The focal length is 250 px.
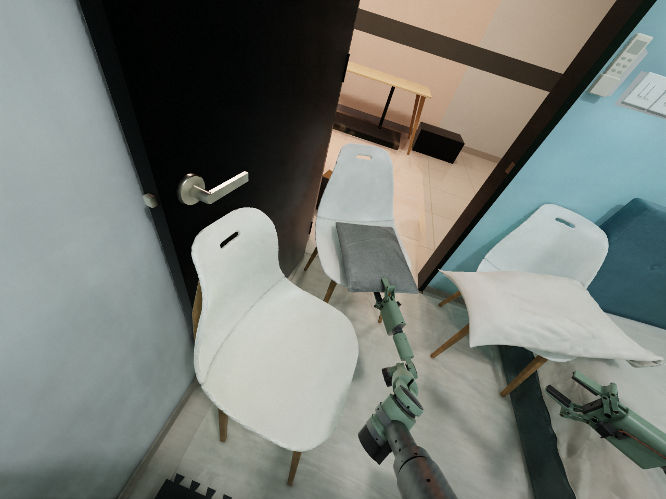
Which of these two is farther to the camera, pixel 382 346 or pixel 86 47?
pixel 382 346

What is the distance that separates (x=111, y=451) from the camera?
61.9 cm

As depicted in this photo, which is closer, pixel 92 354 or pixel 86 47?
pixel 86 47

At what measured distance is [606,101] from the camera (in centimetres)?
87.8

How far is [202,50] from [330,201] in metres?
0.864

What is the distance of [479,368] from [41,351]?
1.655m

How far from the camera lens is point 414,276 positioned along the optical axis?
69.65 inches

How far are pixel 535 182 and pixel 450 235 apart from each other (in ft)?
1.534

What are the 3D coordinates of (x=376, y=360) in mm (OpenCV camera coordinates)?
(219, 560, 1247)

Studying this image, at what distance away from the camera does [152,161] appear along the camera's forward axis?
1.254ft

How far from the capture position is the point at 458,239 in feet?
4.444

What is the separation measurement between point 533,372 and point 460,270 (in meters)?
0.590

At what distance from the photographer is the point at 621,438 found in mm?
539

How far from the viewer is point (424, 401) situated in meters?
1.158

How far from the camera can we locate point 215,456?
864 mm

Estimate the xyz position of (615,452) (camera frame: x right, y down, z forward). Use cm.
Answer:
(91.1, 65.6, 79.7)

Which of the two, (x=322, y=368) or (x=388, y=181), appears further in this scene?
(x=388, y=181)

